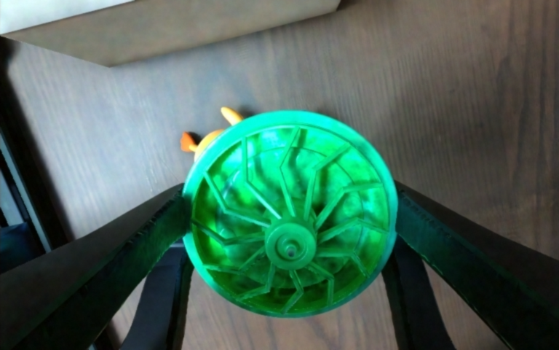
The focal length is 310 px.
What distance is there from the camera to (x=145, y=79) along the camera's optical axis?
24.7 cm

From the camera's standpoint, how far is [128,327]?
28.8 centimetres

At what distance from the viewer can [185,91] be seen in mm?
248

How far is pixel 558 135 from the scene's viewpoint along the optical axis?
0.256 metres

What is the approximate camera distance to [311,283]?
7.5cm

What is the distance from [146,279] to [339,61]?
222 millimetres

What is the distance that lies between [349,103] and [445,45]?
0.284 ft

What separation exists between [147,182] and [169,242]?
21.9 cm

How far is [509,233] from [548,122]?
0.322 feet

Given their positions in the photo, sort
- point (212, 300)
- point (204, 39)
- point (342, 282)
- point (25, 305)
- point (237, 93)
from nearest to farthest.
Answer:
point (25, 305) → point (342, 282) → point (204, 39) → point (237, 93) → point (212, 300)

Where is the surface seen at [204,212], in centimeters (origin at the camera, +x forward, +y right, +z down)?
(7.3, -1.8, 0.9)

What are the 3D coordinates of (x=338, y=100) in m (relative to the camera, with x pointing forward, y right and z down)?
(0.250, 0.048, -0.061)

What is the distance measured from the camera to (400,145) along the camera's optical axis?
0.843 feet

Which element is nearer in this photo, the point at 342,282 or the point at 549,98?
the point at 342,282

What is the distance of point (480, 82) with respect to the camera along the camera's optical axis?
24.8 cm

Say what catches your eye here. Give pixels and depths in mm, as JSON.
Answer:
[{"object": "green round toy", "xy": [293, 217], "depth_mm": 60}]

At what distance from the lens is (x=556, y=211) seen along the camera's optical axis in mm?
268

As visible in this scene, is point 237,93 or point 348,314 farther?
point 348,314
